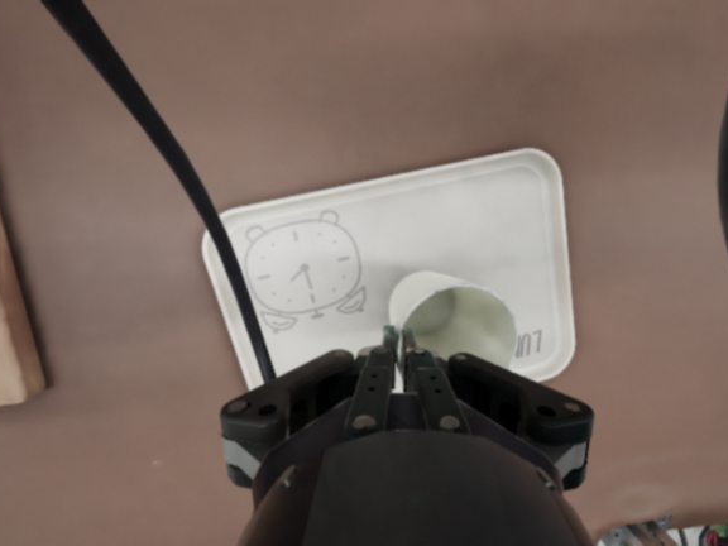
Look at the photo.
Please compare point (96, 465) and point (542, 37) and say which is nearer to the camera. point (542, 37)
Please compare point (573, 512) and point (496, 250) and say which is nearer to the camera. point (573, 512)
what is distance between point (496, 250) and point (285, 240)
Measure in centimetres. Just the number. 18.7
